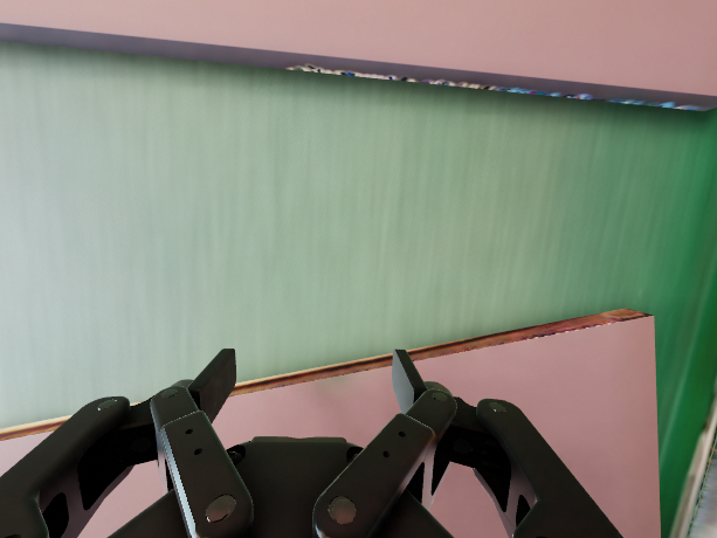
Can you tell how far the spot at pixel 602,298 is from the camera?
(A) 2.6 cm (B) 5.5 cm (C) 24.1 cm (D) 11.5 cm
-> (C)
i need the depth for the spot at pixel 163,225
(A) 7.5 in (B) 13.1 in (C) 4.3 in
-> (A)
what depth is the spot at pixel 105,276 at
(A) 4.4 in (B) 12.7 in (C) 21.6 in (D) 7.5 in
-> (D)
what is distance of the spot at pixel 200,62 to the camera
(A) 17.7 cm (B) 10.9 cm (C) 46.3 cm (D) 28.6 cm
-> (A)
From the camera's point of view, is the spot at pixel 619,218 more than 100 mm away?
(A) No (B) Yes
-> (B)
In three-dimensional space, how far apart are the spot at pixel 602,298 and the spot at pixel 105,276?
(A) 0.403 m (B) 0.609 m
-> (A)
